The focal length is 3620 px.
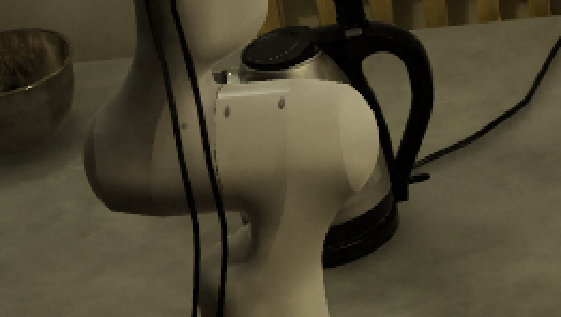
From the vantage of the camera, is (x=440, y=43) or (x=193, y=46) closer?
(x=193, y=46)

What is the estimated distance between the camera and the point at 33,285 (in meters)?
3.743

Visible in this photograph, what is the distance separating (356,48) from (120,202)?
1.861ft

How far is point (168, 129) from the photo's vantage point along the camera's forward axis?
3050 millimetres

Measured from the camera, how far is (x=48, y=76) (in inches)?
155.60

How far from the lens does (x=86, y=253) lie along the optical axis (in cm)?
378.3

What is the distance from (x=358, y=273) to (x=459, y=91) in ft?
1.272

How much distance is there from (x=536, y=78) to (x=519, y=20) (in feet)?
0.548

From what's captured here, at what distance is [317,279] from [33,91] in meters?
0.879

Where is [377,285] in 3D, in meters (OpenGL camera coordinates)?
(0.097, -0.127, -3.607)

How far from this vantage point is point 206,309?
314.2 cm

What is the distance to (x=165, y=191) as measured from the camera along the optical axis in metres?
3.075

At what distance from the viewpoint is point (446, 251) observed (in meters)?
3.643

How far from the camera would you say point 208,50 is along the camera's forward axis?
3.011 metres

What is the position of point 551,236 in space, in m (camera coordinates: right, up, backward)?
(0.272, -0.078, -3.630)

